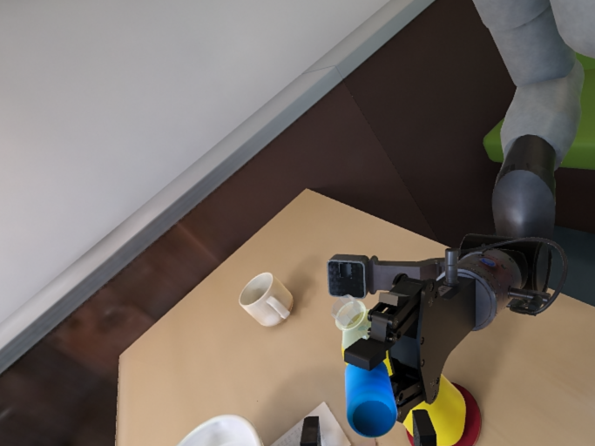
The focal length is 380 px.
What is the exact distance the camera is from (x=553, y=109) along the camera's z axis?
0.445 meters

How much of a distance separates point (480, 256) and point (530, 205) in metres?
0.148

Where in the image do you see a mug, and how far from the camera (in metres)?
(263, 301), 0.731 metres

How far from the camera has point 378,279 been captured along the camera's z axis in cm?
38.8

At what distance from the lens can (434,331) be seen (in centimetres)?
25.1

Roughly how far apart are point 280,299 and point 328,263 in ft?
1.234

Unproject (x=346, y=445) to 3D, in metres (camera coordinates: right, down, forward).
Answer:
(0.066, 0.288, 0.488)

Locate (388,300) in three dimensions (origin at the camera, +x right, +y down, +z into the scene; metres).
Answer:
(0.057, 0.048, 0.229)

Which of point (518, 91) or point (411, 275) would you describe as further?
point (518, 91)

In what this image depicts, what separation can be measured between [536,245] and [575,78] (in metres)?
0.295

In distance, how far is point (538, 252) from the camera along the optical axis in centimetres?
35.2

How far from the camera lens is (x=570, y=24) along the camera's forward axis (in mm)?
275

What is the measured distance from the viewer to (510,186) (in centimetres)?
43.1

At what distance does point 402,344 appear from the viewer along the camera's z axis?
24.8 centimetres

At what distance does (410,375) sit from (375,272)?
0.447 ft

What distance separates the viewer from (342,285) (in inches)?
15.53

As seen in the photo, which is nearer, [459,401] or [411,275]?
[411,275]

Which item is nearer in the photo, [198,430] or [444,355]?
[444,355]
